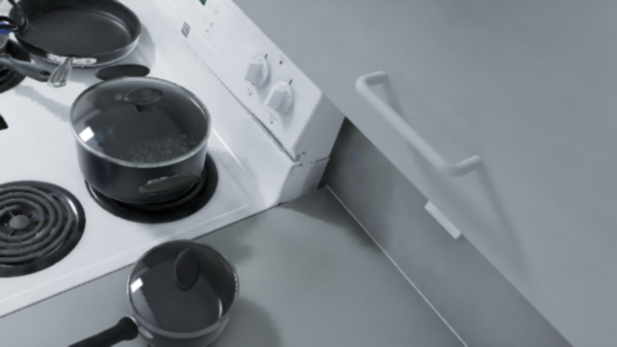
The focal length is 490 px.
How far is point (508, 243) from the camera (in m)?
0.323
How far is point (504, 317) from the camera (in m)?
0.745
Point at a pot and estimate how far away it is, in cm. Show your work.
Pixel: (124, 178)
Edge pixels: (80, 170), (201, 171)
Size in the image = √((201 − 80)² + (171 − 170)²) = 121 px
True size ≈ 19.9 cm
Distance = focal length × true size ÷ size in the image = 490 × 19.9 ÷ 121 = 80.6 cm
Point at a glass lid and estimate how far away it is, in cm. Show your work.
Pixel: (187, 298)
Edge pixels: (126, 288), (238, 288)
Size in the image = 238 − 126 = 112 px
True size ≈ 15.2 cm
Distance = focal length × true size ÷ size in the image = 490 × 15.2 ÷ 112 = 66.5 cm
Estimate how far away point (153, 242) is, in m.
0.808
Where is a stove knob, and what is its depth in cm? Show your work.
Pixel: (251, 73)
Edge pixels: (251, 83), (264, 58)
Size in the image = √((264 − 251)² + (83 − 58)²) = 28 px
True size ≈ 4.8 cm
Distance = focal length × true size ÷ size in the image = 490 × 4.8 ÷ 28 = 84.0 cm
